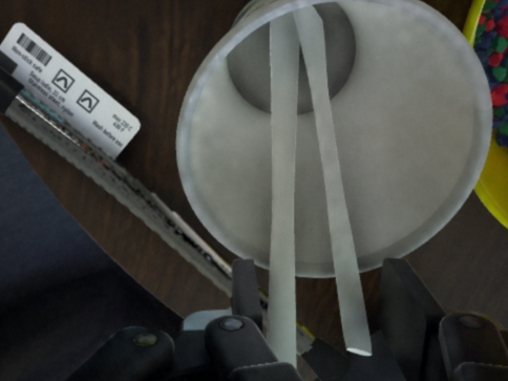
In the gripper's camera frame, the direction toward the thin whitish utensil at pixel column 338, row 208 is up.
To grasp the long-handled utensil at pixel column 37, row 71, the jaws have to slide left.
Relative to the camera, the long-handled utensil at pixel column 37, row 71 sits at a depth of 26.1 centimeters.
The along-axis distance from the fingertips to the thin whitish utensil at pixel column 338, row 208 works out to 2.0 centimeters.
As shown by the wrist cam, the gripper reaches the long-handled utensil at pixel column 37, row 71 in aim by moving up.
